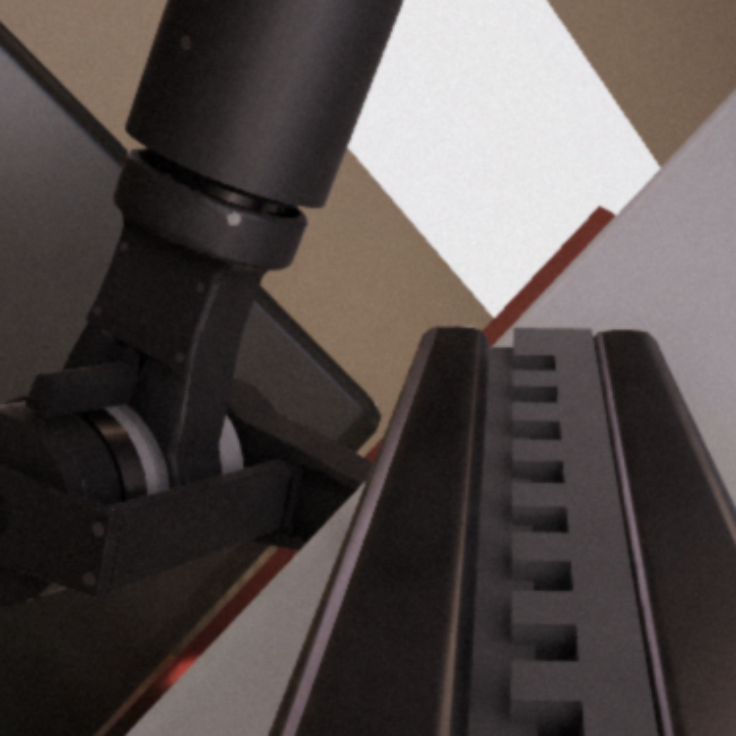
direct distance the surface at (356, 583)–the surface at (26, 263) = 5 feet.
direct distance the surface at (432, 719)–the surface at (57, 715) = 5 feet.
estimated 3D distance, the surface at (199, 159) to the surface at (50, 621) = 4 feet.
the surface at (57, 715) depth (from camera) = 5 feet.
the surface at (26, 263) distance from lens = 5 feet.
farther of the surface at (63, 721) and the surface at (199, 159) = The surface at (63, 721).
